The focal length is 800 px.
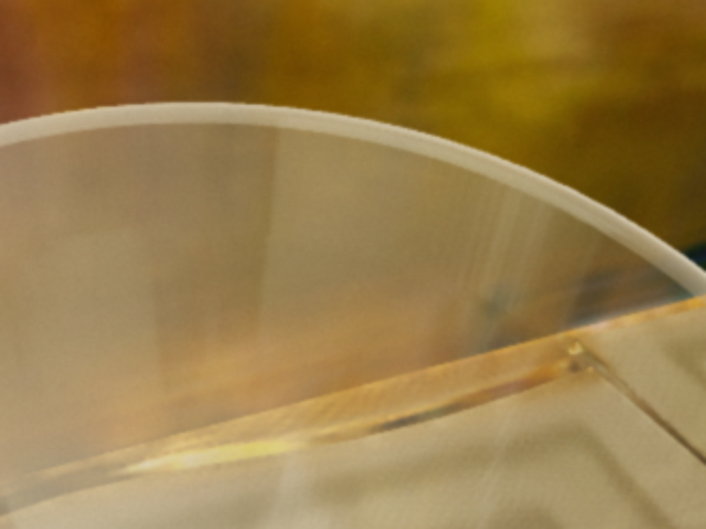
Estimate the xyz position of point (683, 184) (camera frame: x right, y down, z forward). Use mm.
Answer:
(107, -25, 298)

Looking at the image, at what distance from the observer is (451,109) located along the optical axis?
0.745 ft

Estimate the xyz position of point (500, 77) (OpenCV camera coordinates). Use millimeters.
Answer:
(36, -49, 229)

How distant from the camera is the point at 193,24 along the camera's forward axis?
0.17 m

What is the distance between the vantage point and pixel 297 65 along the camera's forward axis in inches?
7.66

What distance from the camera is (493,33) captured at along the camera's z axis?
0.22 m

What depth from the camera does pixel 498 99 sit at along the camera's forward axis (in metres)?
0.23

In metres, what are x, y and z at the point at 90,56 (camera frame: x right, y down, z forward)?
(-0.057, -0.045, 0.167)

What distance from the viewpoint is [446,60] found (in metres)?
0.22

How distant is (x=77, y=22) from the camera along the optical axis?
6.35 inches

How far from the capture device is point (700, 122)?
0.28 metres

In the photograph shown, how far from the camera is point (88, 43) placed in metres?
0.17
